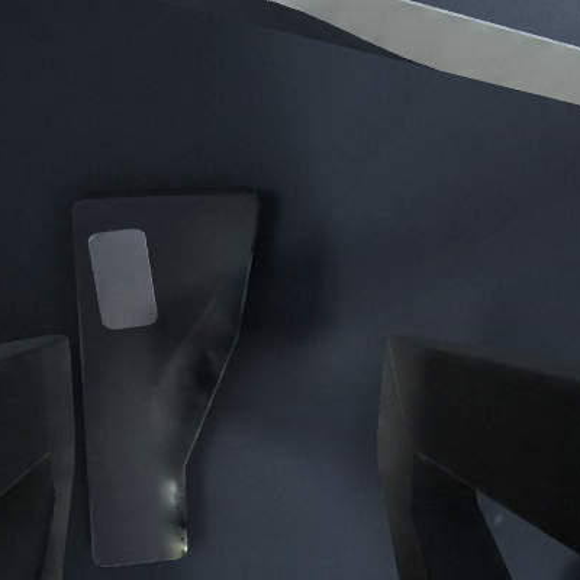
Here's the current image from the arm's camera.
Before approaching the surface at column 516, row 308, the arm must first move 35 mm to the right and 3 mm up.
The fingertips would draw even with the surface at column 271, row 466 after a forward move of 16 mm.
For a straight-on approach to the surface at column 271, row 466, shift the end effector 7 mm to the right and 19 mm down.
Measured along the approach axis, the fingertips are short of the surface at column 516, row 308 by 16 mm.
